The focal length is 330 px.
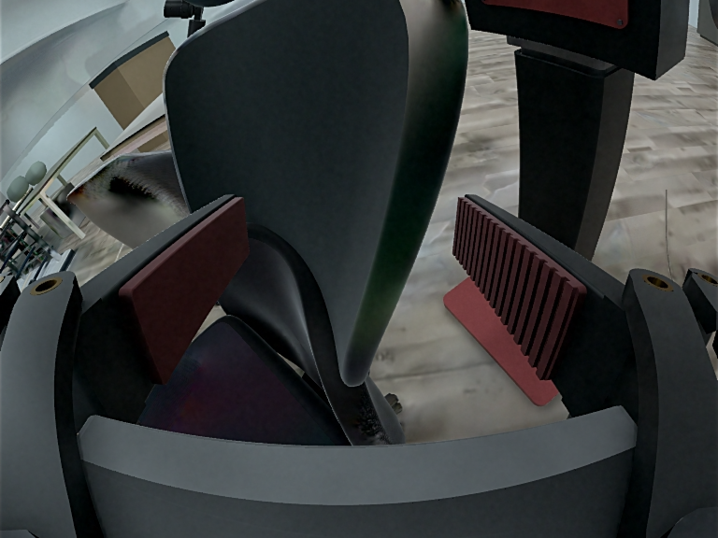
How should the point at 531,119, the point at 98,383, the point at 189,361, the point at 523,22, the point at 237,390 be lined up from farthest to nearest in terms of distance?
1. the point at 189,361
2. the point at 237,390
3. the point at 531,119
4. the point at 523,22
5. the point at 98,383

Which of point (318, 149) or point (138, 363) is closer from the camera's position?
point (138, 363)

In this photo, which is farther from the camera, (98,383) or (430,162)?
(430,162)

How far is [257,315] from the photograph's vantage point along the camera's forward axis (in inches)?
26.36

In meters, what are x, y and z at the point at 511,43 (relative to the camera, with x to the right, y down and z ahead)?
(0.228, -0.336, 0.382)

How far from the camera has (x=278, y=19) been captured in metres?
0.223

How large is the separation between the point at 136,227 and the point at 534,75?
1034 mm

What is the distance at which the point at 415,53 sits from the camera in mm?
109

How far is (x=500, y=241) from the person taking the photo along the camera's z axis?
0.080 meters

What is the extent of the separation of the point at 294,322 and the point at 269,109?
31.1cm

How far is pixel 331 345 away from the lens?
334 millimetres

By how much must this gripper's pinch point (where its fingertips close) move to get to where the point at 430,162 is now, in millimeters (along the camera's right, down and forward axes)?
(33, -26, 12)

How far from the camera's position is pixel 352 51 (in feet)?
0.550

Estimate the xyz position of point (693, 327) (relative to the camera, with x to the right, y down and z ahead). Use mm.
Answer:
(41, 7, 26)

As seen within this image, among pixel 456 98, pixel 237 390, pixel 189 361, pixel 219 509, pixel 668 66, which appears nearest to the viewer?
pixel 219 509

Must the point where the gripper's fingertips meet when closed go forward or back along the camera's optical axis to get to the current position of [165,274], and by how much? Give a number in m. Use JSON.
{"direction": "back", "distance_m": 0.064}

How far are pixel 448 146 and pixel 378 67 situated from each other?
0.060m

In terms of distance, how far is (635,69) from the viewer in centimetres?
24.1

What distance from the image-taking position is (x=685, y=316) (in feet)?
0.093

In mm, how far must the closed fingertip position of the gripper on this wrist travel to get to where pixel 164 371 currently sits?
84

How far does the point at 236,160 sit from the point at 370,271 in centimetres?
32.2

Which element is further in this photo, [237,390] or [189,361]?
[189,361]

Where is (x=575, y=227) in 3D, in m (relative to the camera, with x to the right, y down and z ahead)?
(0.398, -0.076, 0.522)

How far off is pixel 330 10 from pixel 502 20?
0.363 metres

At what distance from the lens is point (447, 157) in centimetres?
13.7

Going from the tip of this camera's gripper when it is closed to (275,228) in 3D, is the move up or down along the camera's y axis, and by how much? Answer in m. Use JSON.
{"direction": "up", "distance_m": 0.033}

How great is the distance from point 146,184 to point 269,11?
64.4cm
